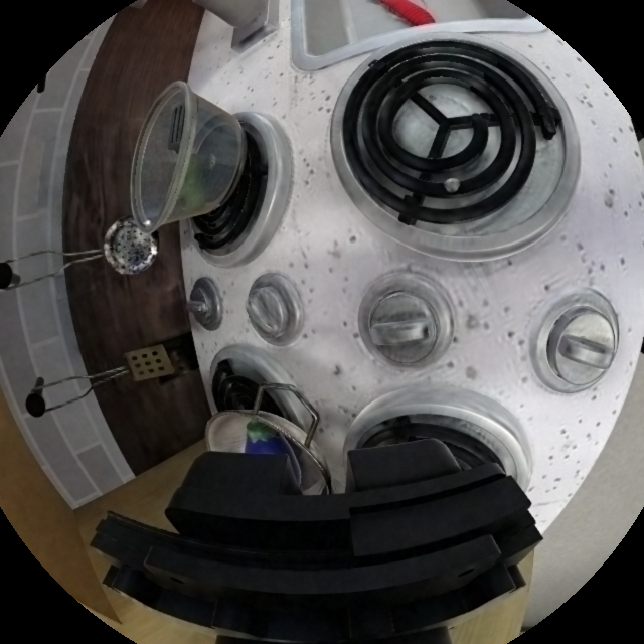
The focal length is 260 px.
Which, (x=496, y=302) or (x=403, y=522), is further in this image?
(x=496, y=302)

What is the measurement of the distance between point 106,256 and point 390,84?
0.218m

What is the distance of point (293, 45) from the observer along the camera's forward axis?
11.2cm

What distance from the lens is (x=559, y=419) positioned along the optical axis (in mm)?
90

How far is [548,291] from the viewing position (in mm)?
86

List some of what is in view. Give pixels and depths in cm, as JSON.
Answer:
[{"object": "hanging silver skimmer", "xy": [111, 255], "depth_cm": 14.6}, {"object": "stove knob", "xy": [393, 320], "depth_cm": 12.4}, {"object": "clear container", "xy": [208, 150], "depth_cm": 11.0}, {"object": "hanging slotted spatula", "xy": [168, 366], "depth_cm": 19.2}]

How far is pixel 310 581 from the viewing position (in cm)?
1.9

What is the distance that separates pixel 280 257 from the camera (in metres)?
0.171

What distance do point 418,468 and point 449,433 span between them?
0.097 m

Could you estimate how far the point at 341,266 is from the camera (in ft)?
0.481

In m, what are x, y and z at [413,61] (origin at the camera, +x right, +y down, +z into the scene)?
(0.044, -0.126, 0.072)

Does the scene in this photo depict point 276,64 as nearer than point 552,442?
No

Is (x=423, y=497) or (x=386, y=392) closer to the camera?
(x=423, y=497)

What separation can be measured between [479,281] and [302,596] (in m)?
0.129

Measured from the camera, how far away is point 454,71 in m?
0.064

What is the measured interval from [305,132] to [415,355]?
0.152 m

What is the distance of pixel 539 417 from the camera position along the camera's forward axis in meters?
0.097

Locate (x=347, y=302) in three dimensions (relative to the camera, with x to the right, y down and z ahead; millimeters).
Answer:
(15, -12, 150)
